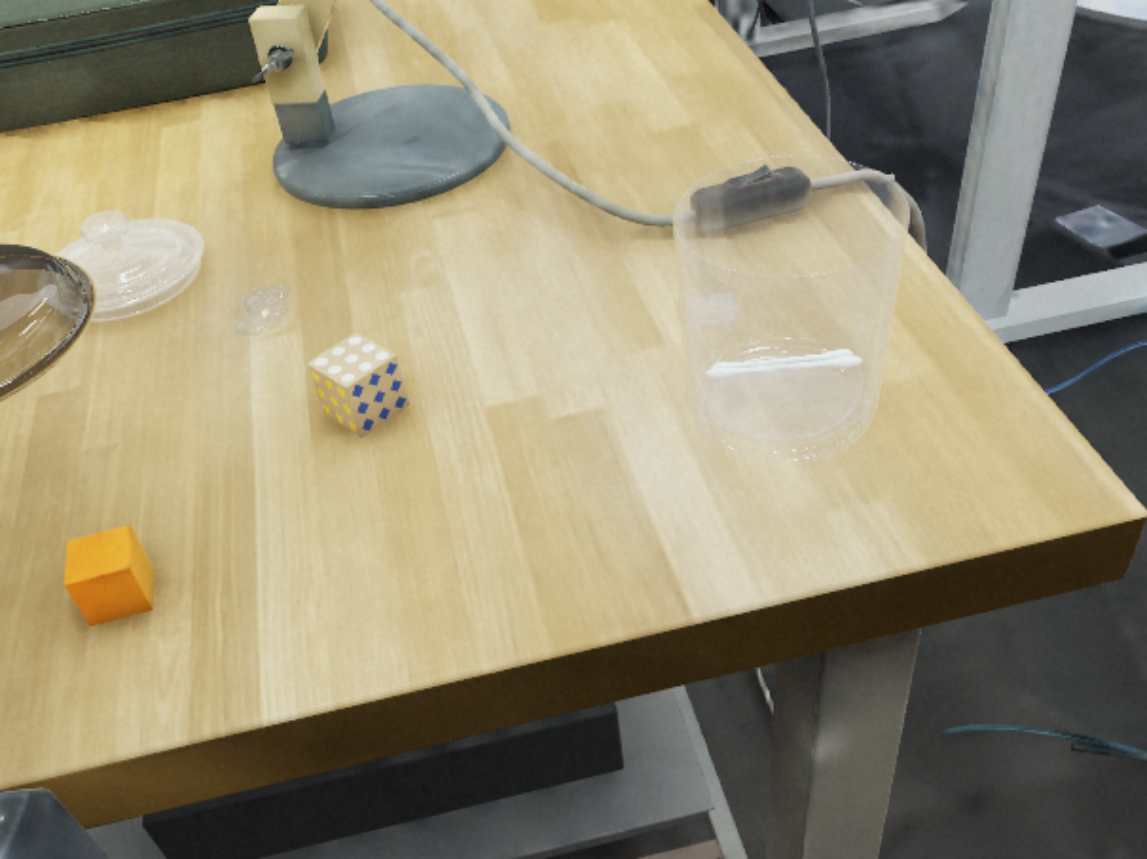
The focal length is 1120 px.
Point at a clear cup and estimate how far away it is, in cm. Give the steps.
Location: (772, 228)
Edge pixels: (791, 155), (791, 464)
Apparent size = 464 - 155 = 309 px
True size: about 12.5 cm
Depth = focal length * true size / apparent size = 1120 * 12.5 / 309 = 45.3 cm
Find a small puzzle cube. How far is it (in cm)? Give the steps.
Location: (344, 370)
Edge pixels: (334, 345), (384, 421)
Apparent size = sqrt((384 - 334)^2 + (421 - 345)^2) = 91 px
True size: about 4.1 cm
Depth = focal length * true size / apparent size = 1120 * 4.1 / 91 = 50.5 cm
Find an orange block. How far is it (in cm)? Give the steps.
Location: (109, 577)
Edge pixels: (98, 533), (119, 617)
Apparent size = sqrt((119 - 98)^2 + (617 - 533)^2) = 87 px
True size: about 3.5 cm
Depth = focal length * true size / apparent size = 1120 * 3.5 / 87 = 45.1 cm
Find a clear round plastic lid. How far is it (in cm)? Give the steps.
Location: (163, 253)
Edge pixels: (109, 210), (160, 305)
Apparent size = sqrt((160 - 109)^2 + (305 - 210)^2) = 108 px
True size: about 6.1 cm
Depth = focal length * true size / apparent size = 1120 * 6.1 / 108 = 63.3 cm
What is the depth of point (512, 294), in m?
0.579
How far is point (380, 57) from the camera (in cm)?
81.2
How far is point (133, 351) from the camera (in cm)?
58.2
